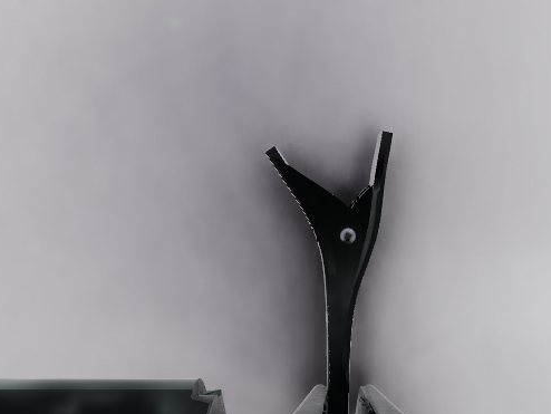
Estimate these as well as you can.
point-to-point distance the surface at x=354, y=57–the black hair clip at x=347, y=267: 4.3 centimetres
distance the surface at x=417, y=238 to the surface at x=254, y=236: 3.4 centimetres
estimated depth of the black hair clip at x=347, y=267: 11.8 centimetres
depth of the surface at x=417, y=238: 12.9 centimetres
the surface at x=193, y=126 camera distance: 13.0 centimetres
